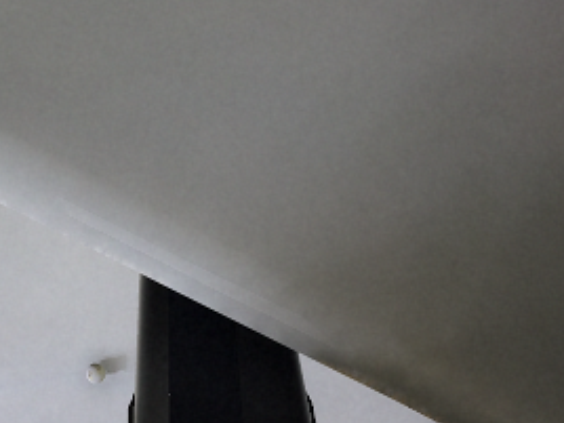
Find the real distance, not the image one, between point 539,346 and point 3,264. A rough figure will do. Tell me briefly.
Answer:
Best guess: 34 cm.
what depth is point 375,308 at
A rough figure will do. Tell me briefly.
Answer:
It's about 7 cm away.
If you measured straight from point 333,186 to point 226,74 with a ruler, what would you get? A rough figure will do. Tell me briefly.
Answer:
Approximately 1 cm.
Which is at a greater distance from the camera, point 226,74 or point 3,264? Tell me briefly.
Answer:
Point 3,264 is farther.
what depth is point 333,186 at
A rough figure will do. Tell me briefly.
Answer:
Around 7 cm.
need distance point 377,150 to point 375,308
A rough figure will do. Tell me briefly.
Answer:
Looks like 1 cm.
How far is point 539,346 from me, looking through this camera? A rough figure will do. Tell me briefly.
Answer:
About 7 cm from the camera.
